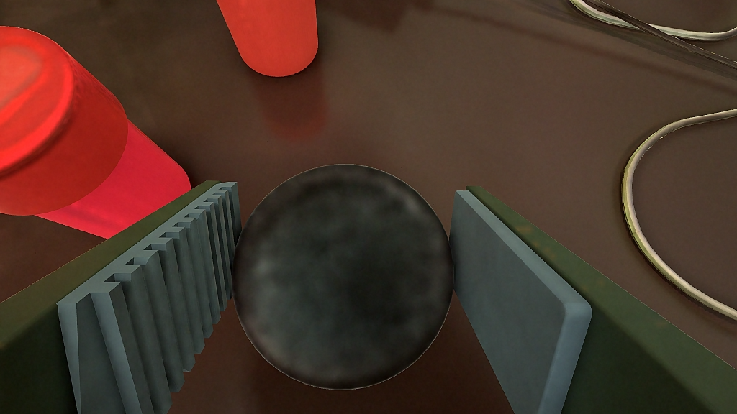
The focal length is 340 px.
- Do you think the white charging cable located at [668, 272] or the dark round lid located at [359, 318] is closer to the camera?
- That would be the dark round lid.
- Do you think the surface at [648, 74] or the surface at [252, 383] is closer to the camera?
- That would be the surface at [252, 383].
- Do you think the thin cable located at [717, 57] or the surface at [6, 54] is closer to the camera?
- That would be the surface at [6, 54].
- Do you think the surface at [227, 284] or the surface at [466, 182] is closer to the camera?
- That would be the surface at [227, 284].
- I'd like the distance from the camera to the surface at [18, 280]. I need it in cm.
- I'd estimate 15.0cm.
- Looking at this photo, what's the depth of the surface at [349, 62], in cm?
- It's about 19.8cm away.
